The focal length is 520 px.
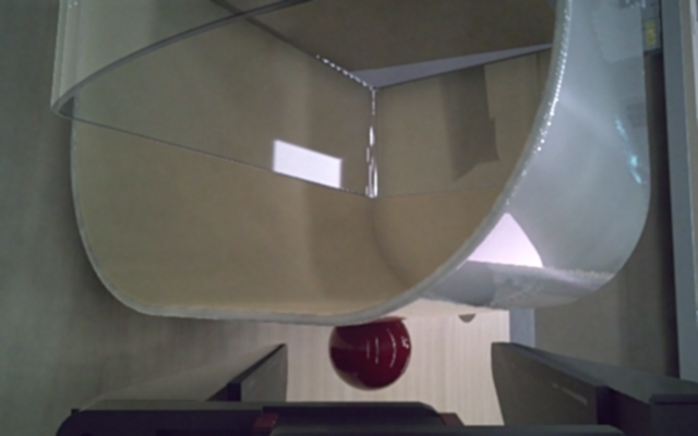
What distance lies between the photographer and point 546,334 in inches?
60.28

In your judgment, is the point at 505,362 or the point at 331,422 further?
the point at 505,362

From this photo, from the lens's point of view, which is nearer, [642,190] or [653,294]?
[642,190]

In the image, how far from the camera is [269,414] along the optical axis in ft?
0.27

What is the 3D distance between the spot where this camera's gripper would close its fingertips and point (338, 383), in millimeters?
82

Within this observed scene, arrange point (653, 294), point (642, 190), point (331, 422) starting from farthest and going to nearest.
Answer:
point (653, 294) > point (642, 190) > point (331, 422)

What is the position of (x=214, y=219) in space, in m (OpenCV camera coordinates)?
(-0.046, 0.001, 0.177)

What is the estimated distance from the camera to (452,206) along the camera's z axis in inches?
9.56

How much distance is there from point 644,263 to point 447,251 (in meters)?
1.38

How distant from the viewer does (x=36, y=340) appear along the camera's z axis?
0.14 meters

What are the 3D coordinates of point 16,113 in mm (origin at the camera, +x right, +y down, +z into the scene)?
(-87, -27, 136)

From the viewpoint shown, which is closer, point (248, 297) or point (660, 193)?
point (248, 297)

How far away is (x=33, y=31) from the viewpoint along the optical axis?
14.0 centimetres

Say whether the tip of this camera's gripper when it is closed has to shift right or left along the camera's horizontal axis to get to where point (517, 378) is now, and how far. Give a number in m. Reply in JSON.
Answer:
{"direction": "right", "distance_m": 0.032}

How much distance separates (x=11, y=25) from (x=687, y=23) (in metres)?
1.62

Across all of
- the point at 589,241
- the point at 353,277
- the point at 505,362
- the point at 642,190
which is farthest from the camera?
the point at 353,277

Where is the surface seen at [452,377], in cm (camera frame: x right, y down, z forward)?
(6.6, 10.3, 33.6)

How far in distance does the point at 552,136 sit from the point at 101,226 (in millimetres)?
118

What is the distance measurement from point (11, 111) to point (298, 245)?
0.347ft

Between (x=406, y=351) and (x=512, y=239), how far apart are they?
73 millimetres

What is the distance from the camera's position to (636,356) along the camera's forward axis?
139.3cm

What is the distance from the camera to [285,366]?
0.517 feet

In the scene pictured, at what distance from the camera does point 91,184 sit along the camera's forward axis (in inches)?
5.69

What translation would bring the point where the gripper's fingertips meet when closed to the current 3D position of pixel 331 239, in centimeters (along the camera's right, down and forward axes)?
(-2.2, -4.3, 6.6)

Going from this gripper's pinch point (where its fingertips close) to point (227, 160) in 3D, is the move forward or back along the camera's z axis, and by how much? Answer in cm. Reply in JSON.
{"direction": "forward", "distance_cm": 2.5}

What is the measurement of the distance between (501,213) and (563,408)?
6.3cm

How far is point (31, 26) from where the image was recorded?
0.459 feet
